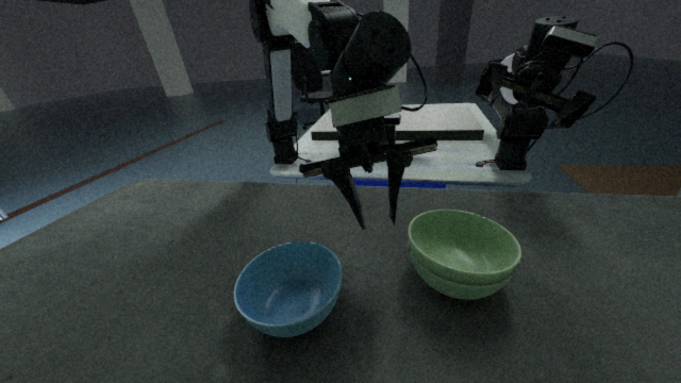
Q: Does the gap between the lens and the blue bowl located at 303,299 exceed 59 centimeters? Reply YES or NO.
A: NO.
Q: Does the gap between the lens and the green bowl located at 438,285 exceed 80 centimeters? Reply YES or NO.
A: NO.
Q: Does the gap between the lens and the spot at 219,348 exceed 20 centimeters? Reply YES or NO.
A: YES.
